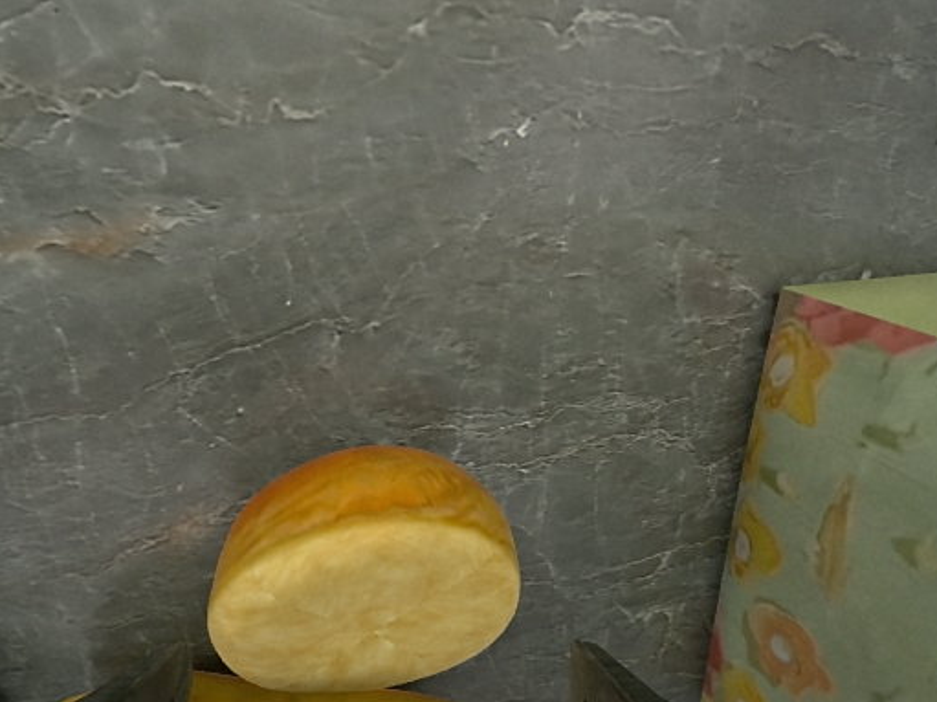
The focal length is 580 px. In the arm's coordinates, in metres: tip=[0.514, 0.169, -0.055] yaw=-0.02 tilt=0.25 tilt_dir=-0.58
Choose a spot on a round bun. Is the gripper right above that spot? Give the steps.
Round bun: at (343, 592)
Spot straight below the gripper: (369, 609)
Gap right in the picture ≈ -0.007 m
Gap up in the picture ≈ 0.012 m
Picture right, in the arm's axes = (cos(yaw), sin(yaw)) = (cos(-0.02), sin(-0.02)) = (1.000, -0.020)
Picture up, in the arm's axes = (-sin(yaw), cos(yaw)) = (0.020, 1.000)
Move = gap right × picture right + gap up × picture up = -0.007 × (1.000, -0.020) + 0.012 × (0.020, 1.000) = (-0.007, 0.012) m
Target = tip + move = (0.514, 0.169) + (-0.007, 0.012) = (0.507, 0.181) m
Length of the move = √((-0.007)² + 0.012²) = 0.014 m
Lined up (within 0.02 m)? 0.014 < 0.02, so yes
